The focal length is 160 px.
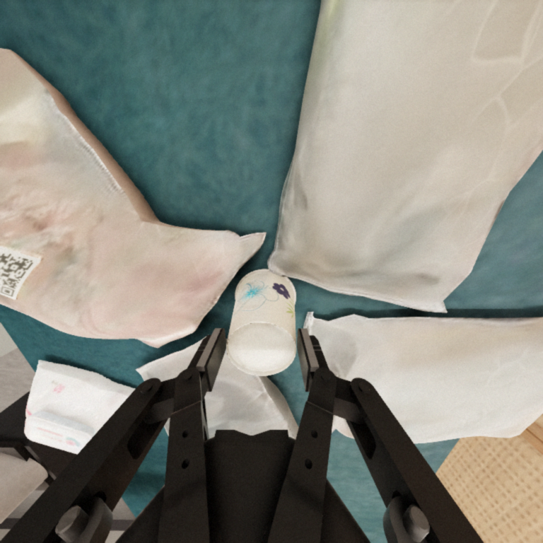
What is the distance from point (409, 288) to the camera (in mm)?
170

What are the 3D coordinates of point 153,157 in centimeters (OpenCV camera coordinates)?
(-10.7, -10.4, 14.9)

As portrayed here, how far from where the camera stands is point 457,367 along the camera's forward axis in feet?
0.598

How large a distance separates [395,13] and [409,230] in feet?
0.406

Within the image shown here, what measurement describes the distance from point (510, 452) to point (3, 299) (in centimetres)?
112.1

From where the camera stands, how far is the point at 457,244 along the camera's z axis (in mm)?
146

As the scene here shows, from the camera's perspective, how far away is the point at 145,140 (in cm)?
14.5

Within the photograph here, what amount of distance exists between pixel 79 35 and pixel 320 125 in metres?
0.194

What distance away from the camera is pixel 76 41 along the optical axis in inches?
4.86

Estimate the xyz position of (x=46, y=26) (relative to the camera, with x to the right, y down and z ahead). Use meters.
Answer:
(-0.166, -0.181, 0.121)

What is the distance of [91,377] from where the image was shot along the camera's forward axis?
0.235m

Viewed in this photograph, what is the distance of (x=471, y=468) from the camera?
56.7 cm

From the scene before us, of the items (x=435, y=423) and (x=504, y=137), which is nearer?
(x=504, y=137)

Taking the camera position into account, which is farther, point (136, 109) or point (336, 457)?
point (336, 457)

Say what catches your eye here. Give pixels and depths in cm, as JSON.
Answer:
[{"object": "white paper cup", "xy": [257, 329], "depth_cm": 12.0}]

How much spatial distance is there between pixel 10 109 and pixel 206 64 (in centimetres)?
14.9

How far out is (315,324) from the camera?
20.2cm

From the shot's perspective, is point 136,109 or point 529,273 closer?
point 136,109
